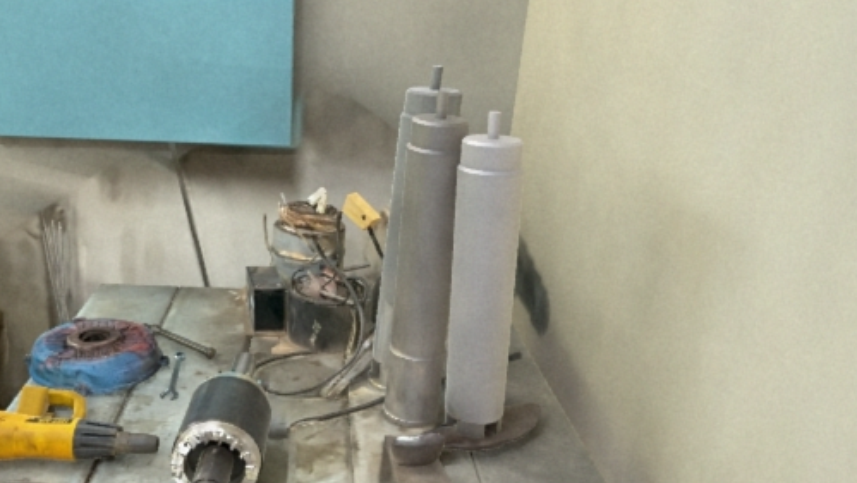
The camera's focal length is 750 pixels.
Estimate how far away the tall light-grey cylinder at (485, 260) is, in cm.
109.9
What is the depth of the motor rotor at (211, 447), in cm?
100.0
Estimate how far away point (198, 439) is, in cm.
98.3
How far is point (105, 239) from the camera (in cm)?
230.6
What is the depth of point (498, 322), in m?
1.084
